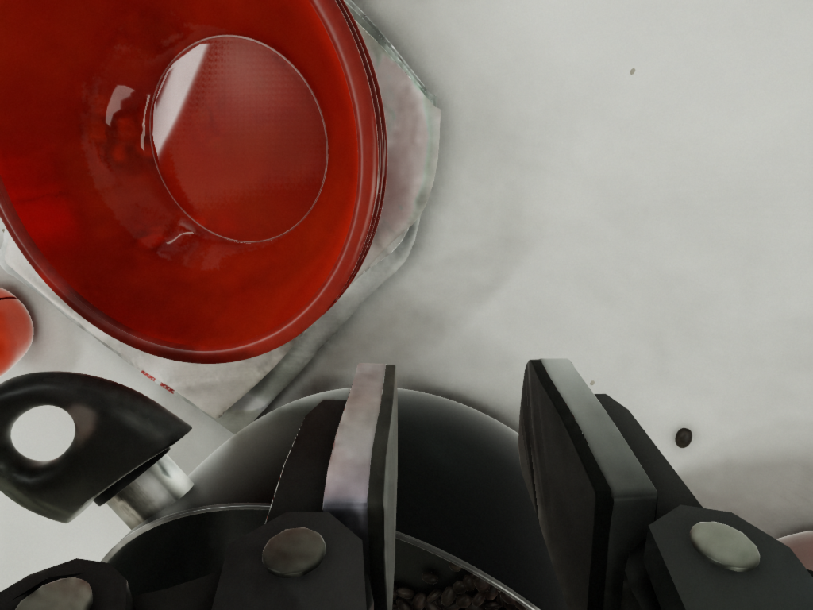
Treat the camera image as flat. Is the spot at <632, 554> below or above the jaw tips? below
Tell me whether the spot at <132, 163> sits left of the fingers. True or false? true
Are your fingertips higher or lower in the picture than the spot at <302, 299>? lower
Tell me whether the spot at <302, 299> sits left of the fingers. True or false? true
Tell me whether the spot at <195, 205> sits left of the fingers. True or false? true
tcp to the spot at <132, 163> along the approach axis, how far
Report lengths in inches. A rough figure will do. 7 in
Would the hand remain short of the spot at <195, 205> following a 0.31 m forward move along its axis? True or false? false
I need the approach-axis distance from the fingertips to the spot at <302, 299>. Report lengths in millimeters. 106 mm
